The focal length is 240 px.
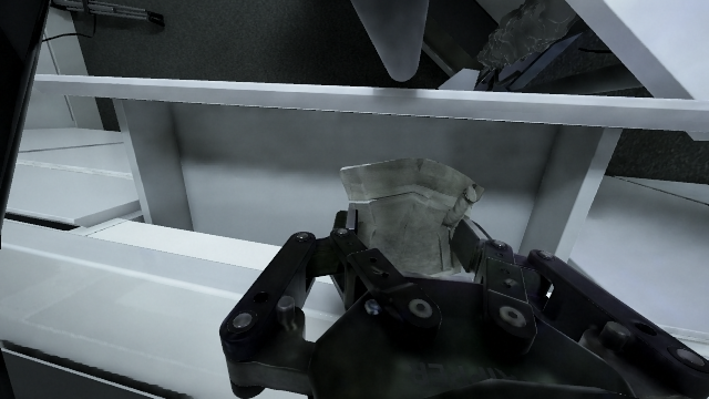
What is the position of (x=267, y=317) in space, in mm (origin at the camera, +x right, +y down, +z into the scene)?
(-25, 34, 70)

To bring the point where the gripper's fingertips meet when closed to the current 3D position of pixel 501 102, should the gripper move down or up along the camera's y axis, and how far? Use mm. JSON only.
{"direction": "up", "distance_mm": 79}

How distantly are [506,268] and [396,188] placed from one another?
0.215 ft

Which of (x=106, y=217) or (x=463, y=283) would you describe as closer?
(x=463, y=283)

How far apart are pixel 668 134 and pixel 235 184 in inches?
52.25

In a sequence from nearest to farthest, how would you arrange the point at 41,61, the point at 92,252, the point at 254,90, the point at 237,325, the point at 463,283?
the point at 237,325, the point at 463,283, the point at 254,90, the point at 92,252, the point at 41,61

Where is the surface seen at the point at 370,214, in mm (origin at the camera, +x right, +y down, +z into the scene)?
(10, 9, 143)

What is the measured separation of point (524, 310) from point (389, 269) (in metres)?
0.040

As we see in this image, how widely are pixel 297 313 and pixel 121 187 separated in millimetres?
518

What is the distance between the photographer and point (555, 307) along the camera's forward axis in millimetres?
98

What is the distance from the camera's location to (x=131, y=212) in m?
0.366

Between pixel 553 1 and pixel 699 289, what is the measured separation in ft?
1.065

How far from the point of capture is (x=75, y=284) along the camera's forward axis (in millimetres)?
233

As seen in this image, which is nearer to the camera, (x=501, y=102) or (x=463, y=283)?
(x=463, y=283)

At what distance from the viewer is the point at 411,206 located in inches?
5.52

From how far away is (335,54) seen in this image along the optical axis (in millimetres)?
936

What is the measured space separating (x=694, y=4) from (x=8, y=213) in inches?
31.31

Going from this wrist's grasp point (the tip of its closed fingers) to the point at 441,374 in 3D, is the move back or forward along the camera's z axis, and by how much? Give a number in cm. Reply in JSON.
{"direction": "back", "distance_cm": 10.8}

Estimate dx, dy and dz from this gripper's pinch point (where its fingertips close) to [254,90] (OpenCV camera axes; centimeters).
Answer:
(-11.6, -10.3, 3.1)

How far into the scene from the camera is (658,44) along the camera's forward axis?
19.7cm

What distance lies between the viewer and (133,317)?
0.230m

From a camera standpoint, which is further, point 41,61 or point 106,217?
point 41,61

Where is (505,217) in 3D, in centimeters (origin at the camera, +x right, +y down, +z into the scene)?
(19.8, 2.4, 31.3)

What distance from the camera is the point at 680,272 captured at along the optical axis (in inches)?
10.39

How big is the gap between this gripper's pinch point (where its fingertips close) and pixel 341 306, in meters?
0.085

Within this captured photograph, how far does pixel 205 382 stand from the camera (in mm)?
241

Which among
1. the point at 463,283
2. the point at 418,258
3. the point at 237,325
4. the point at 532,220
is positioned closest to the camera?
the point at 237,325
